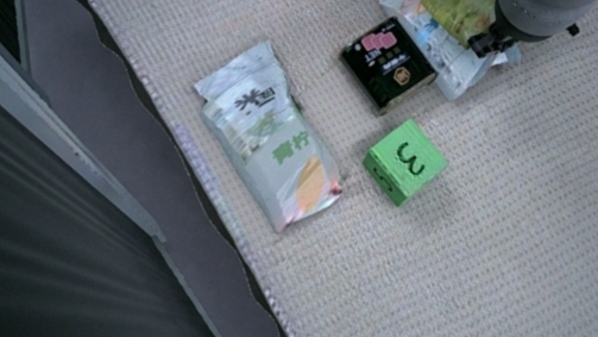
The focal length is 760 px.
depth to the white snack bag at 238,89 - 95.4 centimetres.
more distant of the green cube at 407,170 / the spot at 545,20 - The green cube at 407,170.
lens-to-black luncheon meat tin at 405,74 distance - 94.4 centimetres.
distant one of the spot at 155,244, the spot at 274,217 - The spot at 155,244.
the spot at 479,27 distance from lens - 92.2 centimetres.
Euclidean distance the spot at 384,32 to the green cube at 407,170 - 18.4 centimetres.
